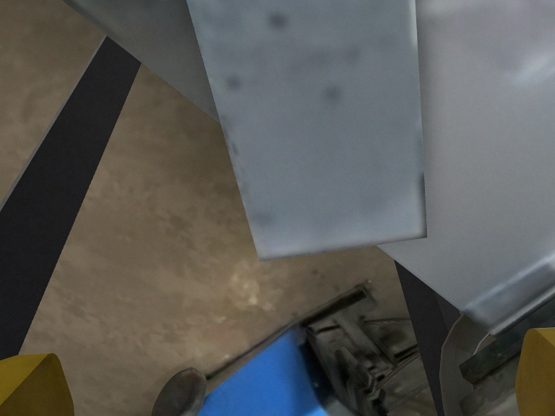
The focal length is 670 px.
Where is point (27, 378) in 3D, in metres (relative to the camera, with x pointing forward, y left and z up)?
(0.083, 0.031, -0.021)

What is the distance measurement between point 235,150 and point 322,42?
0.093ft

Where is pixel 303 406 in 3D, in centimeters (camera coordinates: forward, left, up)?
(110.2, -4.4, -33.0)

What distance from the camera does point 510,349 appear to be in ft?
0.56

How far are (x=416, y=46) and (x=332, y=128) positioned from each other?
0.02 metres

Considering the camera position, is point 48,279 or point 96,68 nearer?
point 48,279

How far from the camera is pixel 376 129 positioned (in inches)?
5.34

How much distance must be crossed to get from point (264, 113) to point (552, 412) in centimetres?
7.6

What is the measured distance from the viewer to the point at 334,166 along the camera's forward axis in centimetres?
14.0

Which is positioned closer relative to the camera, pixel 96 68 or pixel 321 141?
pixel 321 141

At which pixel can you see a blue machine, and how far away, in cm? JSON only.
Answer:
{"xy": [259, 387], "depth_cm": 122.9}

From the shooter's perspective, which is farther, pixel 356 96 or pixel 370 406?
pixel 370 406

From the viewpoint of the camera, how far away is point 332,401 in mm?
1088

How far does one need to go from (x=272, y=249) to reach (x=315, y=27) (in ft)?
0.17

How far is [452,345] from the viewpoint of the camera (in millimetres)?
274

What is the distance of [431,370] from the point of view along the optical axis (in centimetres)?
71.4

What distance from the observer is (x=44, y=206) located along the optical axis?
0.42 meters

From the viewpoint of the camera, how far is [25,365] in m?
0.09
